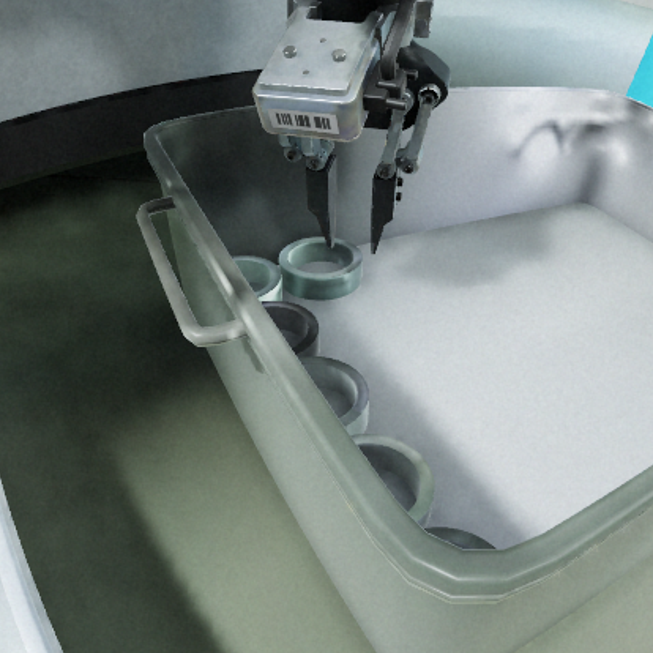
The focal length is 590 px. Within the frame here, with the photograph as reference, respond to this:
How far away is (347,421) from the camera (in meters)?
0.255

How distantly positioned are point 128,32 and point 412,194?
0.815ft

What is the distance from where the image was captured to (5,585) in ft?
0.484

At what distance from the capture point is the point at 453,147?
16.01 inches

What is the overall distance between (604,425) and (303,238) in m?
0.222

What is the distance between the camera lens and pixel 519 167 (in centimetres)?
44.4

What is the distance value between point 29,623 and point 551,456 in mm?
226

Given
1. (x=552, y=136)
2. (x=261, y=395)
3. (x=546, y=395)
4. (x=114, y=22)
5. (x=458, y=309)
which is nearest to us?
(x=261, y=395)

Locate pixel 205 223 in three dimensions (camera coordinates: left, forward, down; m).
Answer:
(0.044, 0.210, -0.037)

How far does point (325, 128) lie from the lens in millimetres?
222

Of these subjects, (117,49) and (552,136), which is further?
(552,136)

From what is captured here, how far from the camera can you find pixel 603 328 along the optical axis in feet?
1.106

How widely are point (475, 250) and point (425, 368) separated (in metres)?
0.141

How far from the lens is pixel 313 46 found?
8.55 inches

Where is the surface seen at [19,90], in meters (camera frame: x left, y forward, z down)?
(0.231, 0.376, -0.174)

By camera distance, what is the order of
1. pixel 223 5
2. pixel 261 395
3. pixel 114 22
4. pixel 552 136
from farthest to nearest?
pixel 552 136 > pixel 223 5 > pixel 114 22 > pixel 261 395

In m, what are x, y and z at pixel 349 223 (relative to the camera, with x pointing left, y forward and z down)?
(-0.015, 0.402, -0.071)

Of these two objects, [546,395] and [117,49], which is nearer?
[546,395]

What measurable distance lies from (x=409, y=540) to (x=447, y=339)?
23.1cm

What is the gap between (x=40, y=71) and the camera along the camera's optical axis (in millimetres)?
376

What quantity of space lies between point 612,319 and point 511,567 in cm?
29.3

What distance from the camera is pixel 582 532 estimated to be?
104 millimetres

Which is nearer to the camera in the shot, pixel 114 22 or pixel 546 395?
pixel 546 395
